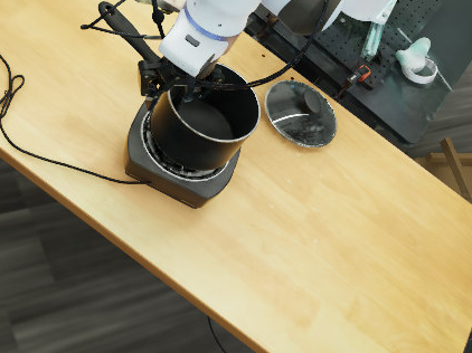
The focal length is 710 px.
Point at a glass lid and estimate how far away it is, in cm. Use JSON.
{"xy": [310, 111], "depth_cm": 142.7}
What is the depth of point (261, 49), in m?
1.534
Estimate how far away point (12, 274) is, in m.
1.849
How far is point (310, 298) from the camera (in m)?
1.252
